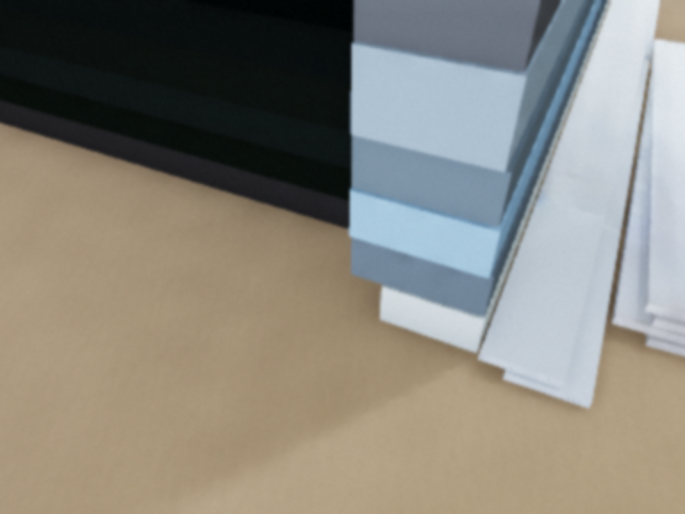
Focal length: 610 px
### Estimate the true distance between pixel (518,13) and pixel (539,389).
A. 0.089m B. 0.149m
B

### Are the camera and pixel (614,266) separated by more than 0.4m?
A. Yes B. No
B

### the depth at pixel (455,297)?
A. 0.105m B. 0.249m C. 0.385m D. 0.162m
B

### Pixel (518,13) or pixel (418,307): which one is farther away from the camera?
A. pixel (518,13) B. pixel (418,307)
B

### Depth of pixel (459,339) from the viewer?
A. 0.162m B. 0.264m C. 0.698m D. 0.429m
B

